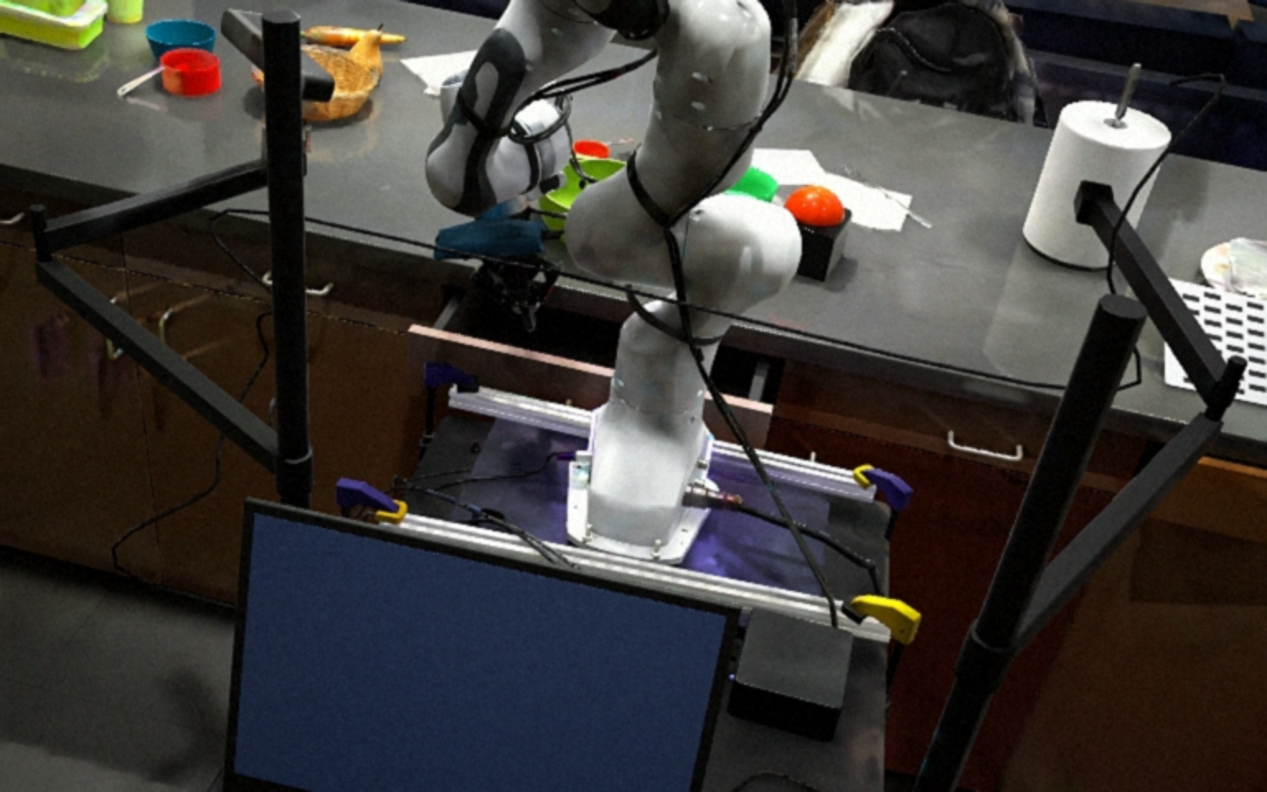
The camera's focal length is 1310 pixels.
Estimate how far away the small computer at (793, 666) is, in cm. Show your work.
True size ≈ 12.4 cm
Endpoints: (776, 729), (806, 620)
Size in pixels = √((806 − 776)² + (729 − 620)²) = 113 px
Distance from the camera = focal length × true size / size in pixels = 1310 × 12.4 / 113 = 143.8 cm
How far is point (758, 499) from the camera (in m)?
1.630
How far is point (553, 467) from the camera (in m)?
1.631
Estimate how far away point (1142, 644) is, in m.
2.006
